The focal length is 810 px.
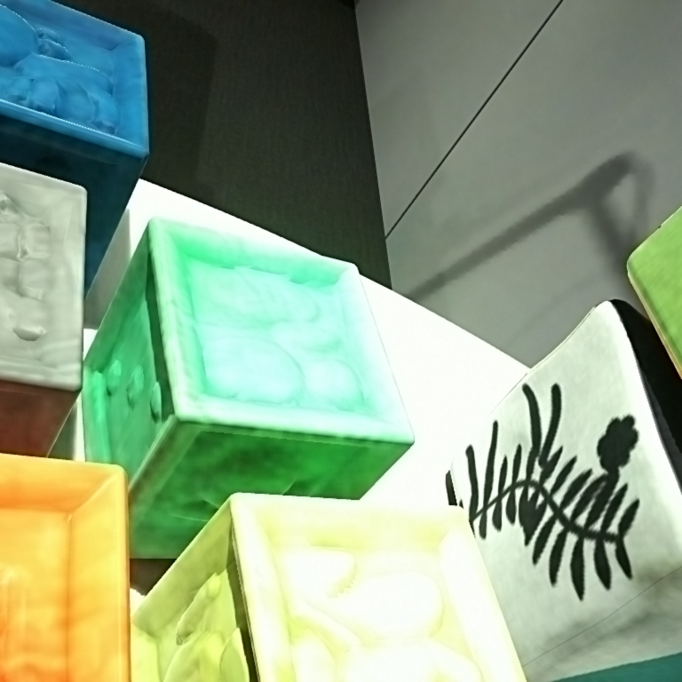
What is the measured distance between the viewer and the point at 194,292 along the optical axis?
0.170 metres

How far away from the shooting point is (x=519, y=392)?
0.744 feet

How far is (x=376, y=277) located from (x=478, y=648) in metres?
1.550

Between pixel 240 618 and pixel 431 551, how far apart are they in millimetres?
42

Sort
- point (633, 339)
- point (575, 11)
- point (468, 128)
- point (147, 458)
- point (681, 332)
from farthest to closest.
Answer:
point (468, 128), point (575, 11), point (633, 339), point (681, 332), point (147, 458)

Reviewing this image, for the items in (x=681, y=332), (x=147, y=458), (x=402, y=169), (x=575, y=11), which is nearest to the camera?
(x=147, y=458)

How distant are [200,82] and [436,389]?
5.643ft

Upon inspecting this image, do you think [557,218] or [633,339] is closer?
[633,339]

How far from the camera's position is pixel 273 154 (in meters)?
1.799

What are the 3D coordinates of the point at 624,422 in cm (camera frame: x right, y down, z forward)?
(6.4, 1.8, 18.4)

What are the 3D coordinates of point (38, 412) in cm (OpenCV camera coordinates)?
(-5.2, 1.2, 14.0)

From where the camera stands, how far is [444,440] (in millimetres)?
262

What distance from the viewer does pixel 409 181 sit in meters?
1.768

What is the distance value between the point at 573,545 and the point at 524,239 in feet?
3.739

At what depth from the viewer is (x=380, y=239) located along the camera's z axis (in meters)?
1.794

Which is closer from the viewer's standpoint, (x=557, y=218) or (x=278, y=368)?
(x=278, y=368)

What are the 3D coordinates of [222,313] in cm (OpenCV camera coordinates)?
(-2.5, -0.6, 17.1)

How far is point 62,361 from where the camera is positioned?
138 mm

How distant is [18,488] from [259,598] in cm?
4.0

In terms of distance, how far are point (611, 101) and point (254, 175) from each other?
774 millimetres

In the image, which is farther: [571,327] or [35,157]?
[571,327]

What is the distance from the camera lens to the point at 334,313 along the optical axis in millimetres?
189

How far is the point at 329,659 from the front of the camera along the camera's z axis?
0.128 m
